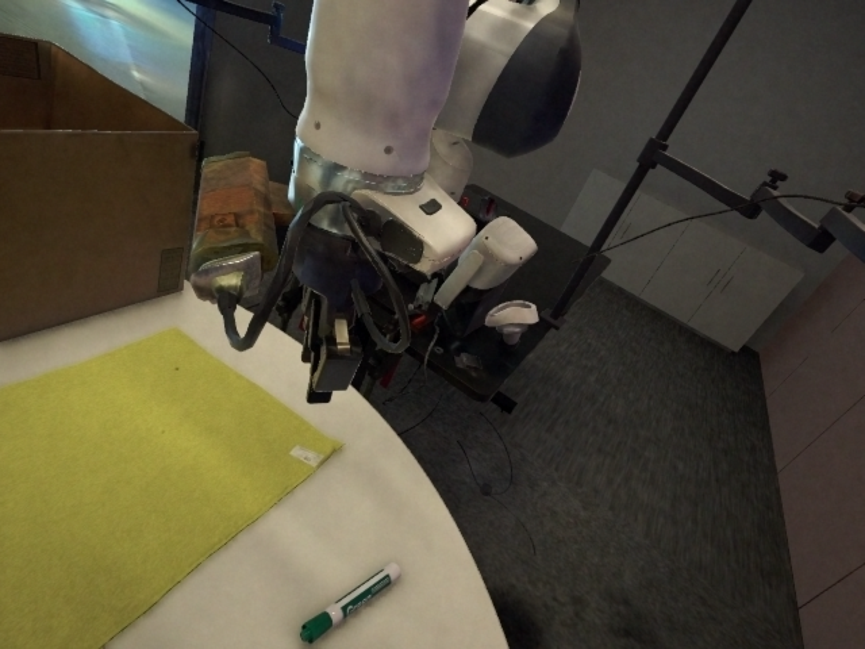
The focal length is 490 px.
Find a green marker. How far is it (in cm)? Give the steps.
Position in the image: (379, 582)
Edge pixels: (331, 616), (398, 566)
Apparent size = sqrt((398 - 331)**2 + (616 - 566)**2) = 84 px
True size ~ 8.9 cm
Distance = focal length * true size / apparent size = 490 * 8.9 / 84 = 51.9 cm
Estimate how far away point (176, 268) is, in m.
0.771
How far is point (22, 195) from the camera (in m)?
0.536
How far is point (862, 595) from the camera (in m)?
1.546
